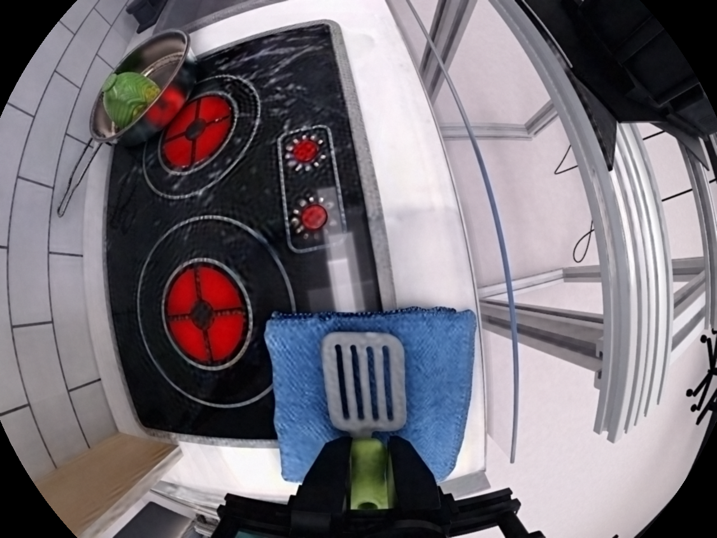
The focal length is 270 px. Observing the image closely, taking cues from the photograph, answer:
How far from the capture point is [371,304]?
0.413 ft

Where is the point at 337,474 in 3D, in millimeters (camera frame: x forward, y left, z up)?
(71, 7, -69)

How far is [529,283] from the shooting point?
63.0cm

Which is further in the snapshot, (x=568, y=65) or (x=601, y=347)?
(x=601, y=347)

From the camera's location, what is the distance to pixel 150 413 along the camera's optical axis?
12.3 cm

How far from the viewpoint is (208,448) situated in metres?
0.126

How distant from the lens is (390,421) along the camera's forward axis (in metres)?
0.100

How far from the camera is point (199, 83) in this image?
13.2 centimetres

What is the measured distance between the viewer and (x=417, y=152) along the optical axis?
13.3cm

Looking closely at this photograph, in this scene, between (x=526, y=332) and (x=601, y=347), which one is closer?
(x=601, y=347)

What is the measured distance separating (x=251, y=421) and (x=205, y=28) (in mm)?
304

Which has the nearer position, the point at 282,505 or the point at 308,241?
the point at 282,505

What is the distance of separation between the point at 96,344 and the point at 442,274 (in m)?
0.249

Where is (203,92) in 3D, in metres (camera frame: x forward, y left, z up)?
(0.131, 0.104, 0.118)

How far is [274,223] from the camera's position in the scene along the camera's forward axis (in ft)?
0.418

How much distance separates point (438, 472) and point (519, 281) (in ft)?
2.065

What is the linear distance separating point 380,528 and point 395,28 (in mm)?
256

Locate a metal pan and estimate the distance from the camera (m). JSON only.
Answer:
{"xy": [162, 56], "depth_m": 0.126}
